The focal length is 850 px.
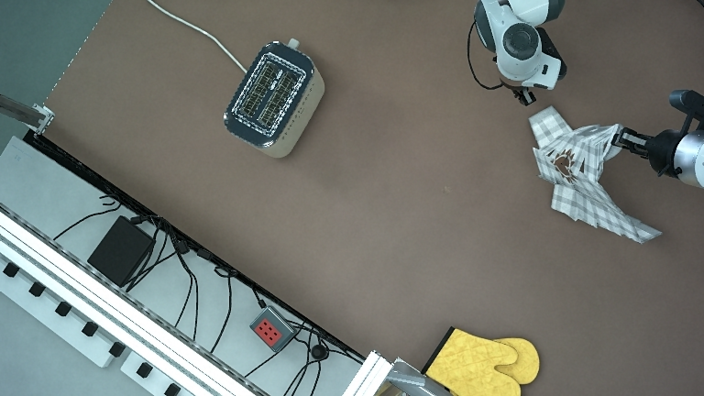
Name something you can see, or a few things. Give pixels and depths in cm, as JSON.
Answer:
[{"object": "checkered cloth", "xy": [572, 195], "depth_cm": 200.7}, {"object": "yellow oven mitt", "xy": [476, 376], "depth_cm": 199.6}]

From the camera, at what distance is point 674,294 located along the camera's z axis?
1990 mm

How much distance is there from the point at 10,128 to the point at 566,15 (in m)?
2.058

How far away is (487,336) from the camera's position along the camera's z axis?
204.3 cm

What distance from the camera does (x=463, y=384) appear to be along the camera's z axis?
1.995m

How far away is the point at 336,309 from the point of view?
6.909 feet

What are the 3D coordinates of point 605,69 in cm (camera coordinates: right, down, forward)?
(62.1, -31.6, 208.1)

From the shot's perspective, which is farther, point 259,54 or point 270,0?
point 270,0

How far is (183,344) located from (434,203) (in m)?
1.253

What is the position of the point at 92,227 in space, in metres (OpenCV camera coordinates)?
(-0.685, 0.079, 2.239)

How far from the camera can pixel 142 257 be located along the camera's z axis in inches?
85.94

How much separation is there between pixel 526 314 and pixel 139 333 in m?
1.281

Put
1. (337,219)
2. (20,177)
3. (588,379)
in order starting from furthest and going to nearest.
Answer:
(20,177) → (337,219) → (588,379)

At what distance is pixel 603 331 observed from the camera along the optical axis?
2.004m

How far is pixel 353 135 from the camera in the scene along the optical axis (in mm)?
2156

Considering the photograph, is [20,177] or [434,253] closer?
[434,253]

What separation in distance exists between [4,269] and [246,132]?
774mm

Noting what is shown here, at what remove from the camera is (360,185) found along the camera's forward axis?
2.137 m
